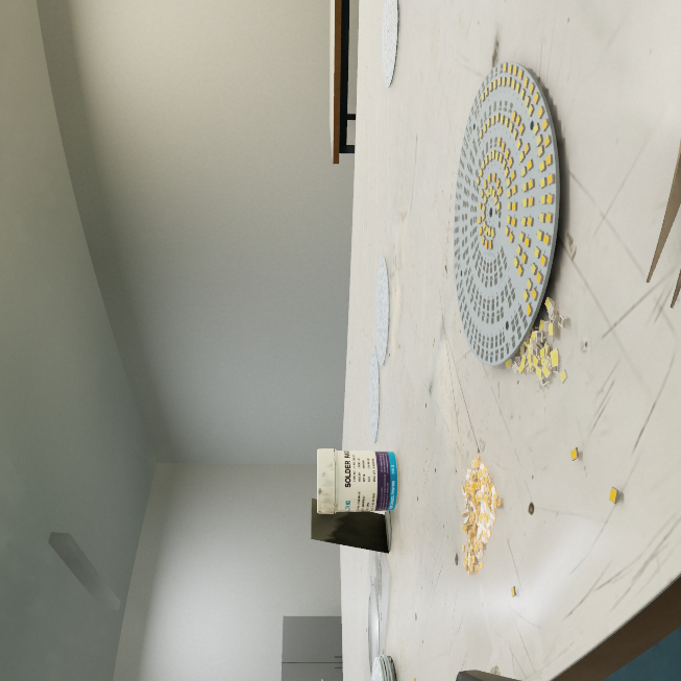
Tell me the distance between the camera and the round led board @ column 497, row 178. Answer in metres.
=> Around 0.19 meters.
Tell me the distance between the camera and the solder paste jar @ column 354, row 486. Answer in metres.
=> Around 0.45 meters.
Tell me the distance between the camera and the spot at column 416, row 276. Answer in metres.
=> Around 0.39 meters.
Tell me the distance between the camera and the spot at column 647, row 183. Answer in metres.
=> Around 0.10 meters.
